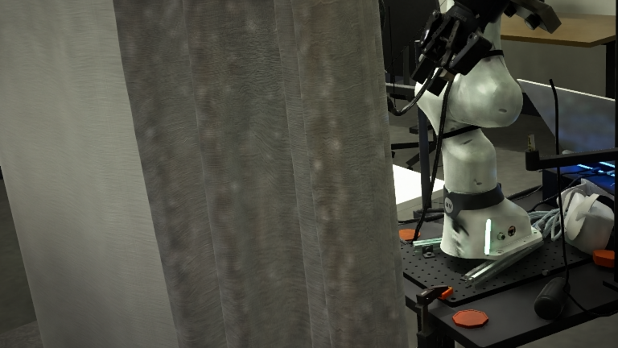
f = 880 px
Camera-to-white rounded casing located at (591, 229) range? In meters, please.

1.87 metres or so.

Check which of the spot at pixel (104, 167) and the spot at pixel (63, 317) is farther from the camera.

Farther: the spot at pixel (63, 317)

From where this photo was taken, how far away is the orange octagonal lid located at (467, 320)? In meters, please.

1.69 metres.

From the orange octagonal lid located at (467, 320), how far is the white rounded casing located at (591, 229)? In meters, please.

Around 0.39 metres.

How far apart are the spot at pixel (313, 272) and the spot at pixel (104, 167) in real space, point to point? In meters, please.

Roughly 0.83 metres in a straight line.

